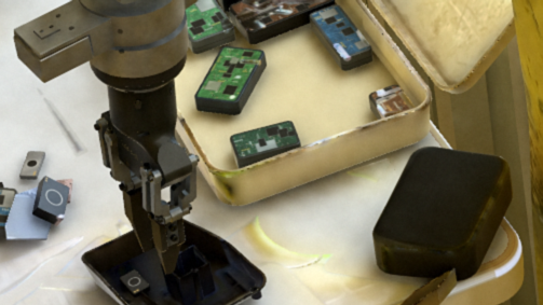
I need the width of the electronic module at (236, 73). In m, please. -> 0.04
